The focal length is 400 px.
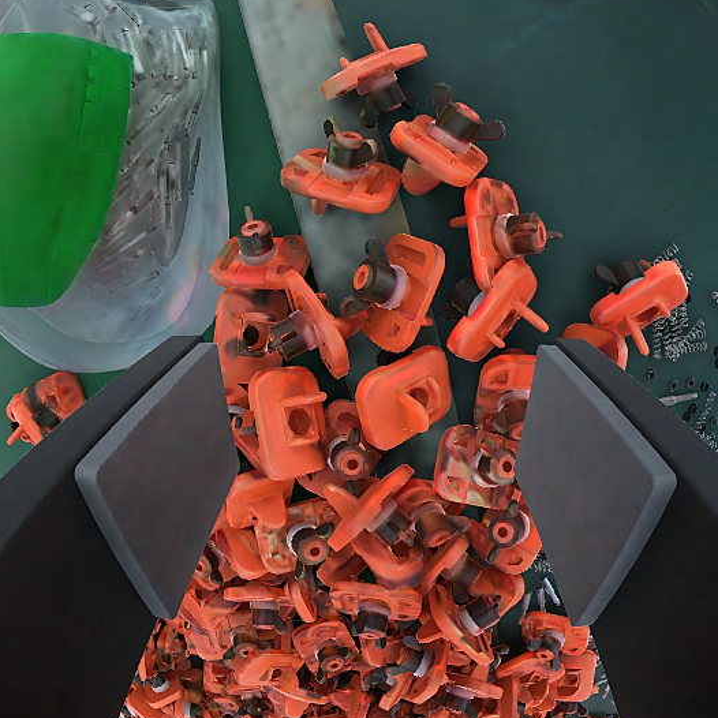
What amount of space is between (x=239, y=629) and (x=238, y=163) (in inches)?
8.29

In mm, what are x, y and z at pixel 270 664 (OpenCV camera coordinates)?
(-43, 145, 149)

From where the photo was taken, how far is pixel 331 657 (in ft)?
0.485

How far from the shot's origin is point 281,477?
0.119 metres

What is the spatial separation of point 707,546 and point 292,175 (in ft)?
0.414

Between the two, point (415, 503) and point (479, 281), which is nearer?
point (479, 281)

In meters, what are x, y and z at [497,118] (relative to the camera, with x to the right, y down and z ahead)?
(0.048, -0.086, 0.118)

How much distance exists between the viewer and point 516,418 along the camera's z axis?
116mm

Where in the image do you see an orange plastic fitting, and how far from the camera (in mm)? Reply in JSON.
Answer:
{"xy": [373, 77], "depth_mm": 105}

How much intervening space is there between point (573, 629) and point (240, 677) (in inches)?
6.42

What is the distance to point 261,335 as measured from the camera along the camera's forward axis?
14.5 cm

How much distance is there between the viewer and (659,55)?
9.6 cm

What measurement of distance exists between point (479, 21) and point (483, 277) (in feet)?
0.345

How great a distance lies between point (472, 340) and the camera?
11.6 centimetres

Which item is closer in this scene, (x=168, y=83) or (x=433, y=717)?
(x=168, y=83)

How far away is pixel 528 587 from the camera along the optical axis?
0.158 meters

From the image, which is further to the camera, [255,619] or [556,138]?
[255,619]

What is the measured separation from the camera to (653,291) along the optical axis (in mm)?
99
